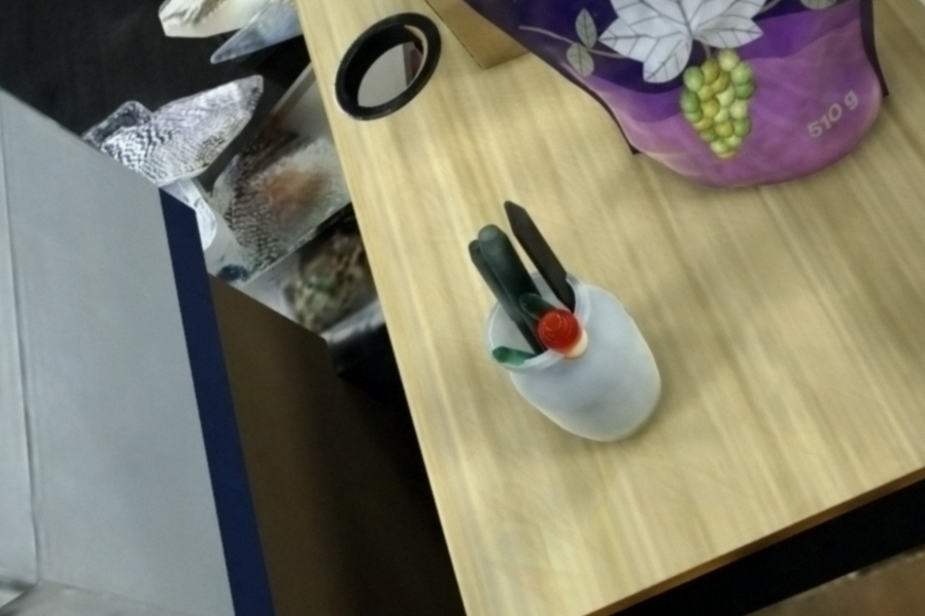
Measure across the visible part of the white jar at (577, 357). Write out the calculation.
Real size ≈ 6.8 cm
Edge pixels: (526, 399), (630, 315)
Apparent size = √((630 − 526)² + (399 − 315)²) = 134 px
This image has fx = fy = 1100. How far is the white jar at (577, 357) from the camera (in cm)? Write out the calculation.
Distance = focal length × real size ÷ apparent size = 1100 × 6.8 ÷ 134 = 55.8 cm
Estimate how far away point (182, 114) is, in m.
1.452
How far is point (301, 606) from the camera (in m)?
1.001
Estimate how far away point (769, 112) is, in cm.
57.4
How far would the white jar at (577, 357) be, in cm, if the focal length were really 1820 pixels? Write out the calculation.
Distance = focal length × real size ÷ apparent size = 1820 × 6.8 ÷ 134 = 92.4 cm
